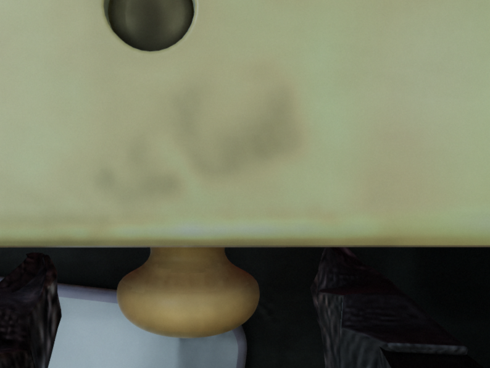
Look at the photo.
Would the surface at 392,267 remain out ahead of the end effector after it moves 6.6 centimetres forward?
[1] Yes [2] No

[2]

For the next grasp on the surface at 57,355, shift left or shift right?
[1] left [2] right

[1]

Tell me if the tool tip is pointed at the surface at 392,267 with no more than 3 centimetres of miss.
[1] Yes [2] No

[2]

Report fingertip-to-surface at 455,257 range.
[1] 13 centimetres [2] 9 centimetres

[2]

